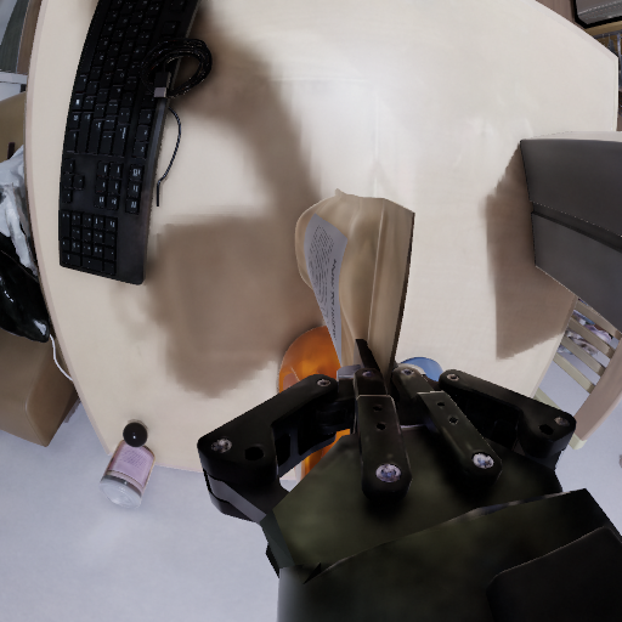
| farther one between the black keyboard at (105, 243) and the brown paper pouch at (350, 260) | black keyboard |
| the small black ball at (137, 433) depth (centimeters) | 47 |
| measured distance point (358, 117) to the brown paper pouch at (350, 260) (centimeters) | 24 |
